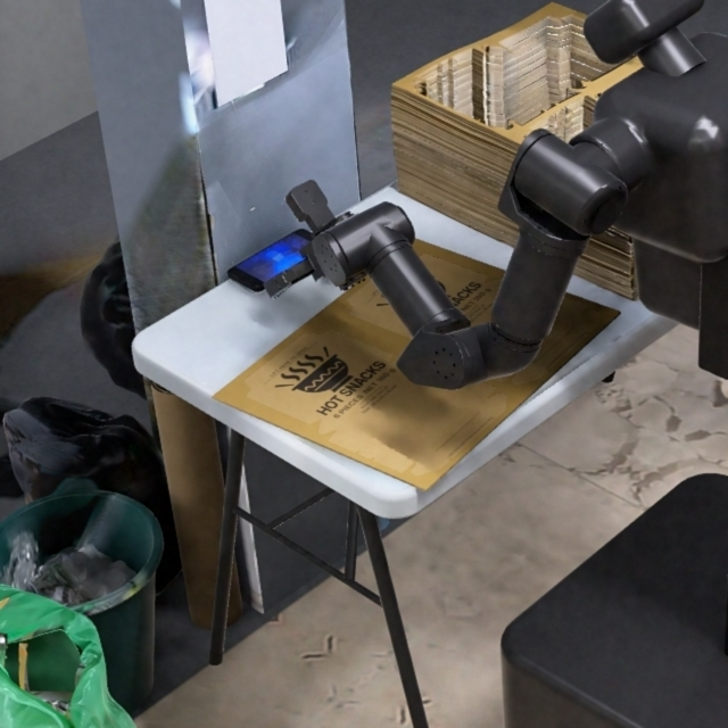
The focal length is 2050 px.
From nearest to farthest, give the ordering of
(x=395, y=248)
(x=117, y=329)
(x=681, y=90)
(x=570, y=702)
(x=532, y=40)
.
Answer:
(x=681, y=90) < (x=395, y=248) < (x=570, y=702) < (x=532, y=40) < (x=117, y=329)

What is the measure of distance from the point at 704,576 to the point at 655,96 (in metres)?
0.95

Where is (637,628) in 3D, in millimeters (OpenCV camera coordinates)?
(428, 414, 3210)

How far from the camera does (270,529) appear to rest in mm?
3319

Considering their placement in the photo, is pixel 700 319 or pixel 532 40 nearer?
pixel 700 319

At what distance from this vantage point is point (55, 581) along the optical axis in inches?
138.62

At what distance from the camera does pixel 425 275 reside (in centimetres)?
289.7

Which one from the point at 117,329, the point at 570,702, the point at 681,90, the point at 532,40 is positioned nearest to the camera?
the point at 681,90

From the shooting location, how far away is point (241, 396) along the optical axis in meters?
3.07

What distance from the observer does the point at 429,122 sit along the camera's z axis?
10.993 ft

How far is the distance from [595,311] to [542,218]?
0.53 metres

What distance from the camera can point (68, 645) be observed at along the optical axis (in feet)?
10.88

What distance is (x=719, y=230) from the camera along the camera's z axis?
2.67m

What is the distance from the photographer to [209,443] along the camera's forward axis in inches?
138.18

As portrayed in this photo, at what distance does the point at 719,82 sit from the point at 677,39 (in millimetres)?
90

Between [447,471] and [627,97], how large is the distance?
0.59m

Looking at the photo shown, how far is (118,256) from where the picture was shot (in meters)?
4.12

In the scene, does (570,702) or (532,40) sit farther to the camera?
(532,40)

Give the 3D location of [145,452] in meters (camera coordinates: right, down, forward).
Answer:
(-0.387, 0.156, 3.620)

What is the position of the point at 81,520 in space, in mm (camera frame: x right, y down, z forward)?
(-495, 274, 3587)

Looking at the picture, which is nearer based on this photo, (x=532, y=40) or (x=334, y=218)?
(x=334, y=218)

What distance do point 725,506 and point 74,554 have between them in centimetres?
112.2

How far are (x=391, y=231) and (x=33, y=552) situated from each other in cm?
103.6
